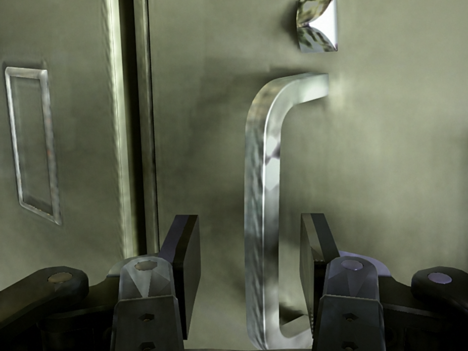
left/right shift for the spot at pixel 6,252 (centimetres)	left 17.3
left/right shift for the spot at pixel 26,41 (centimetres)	left 12.4
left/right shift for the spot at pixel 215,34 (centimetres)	left 1.3
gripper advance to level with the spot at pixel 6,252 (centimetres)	18.2
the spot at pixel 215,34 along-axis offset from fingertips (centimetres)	4.5
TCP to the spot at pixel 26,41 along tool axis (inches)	5.4
